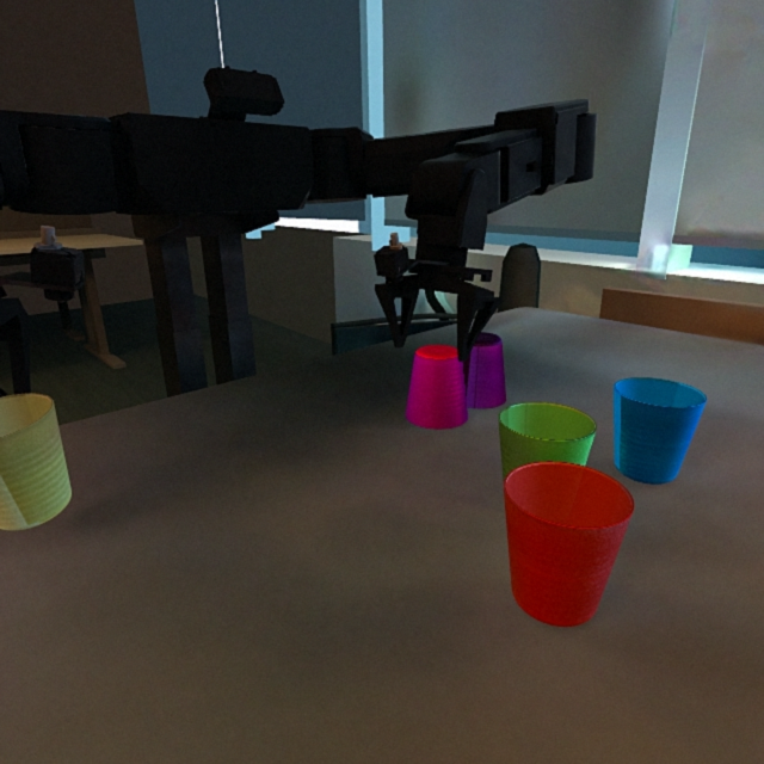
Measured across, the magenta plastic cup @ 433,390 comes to 6 cm.
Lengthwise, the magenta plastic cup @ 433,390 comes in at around 10 cm.
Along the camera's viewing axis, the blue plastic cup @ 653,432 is 46 cm out.
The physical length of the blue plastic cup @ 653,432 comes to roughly 10 cm.
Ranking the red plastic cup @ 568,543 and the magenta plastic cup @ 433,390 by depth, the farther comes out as the magenta plastic cup.
